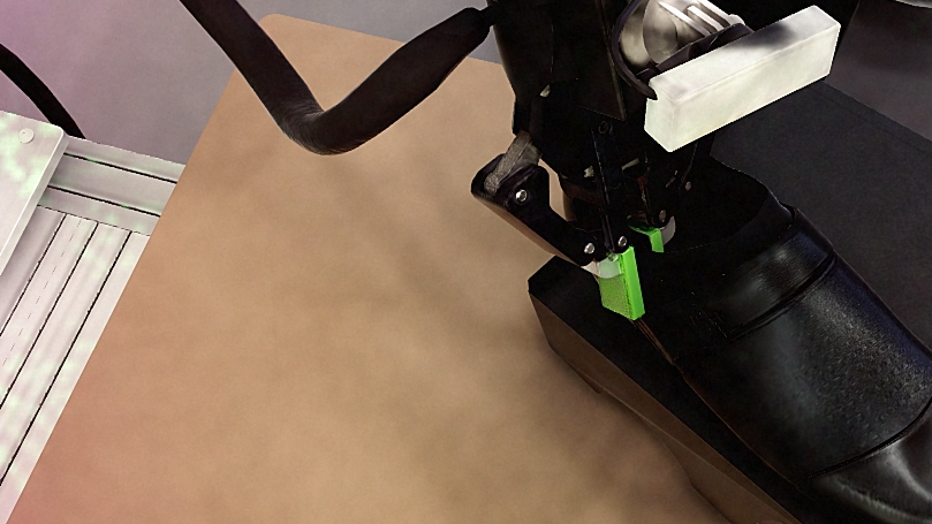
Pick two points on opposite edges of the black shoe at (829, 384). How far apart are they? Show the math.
Actual span ≈ 9.0 cm
Edges: (755, 456), (898, 319)
Span in pixels = √((898 − 755)² + (456 − 319)²) = 198 px
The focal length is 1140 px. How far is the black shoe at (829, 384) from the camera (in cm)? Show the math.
Distance = focal length × actual span / span in pixels = 1140 × 9.0 / 198 = 51.8 cm
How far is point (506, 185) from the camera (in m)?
0.459
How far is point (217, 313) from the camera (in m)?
0.717
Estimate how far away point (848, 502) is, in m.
0.499
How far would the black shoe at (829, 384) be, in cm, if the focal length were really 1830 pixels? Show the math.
Distance = focal length × actual span / span in pixels = 1830 × 9.0 / 198 = 83.2 cm
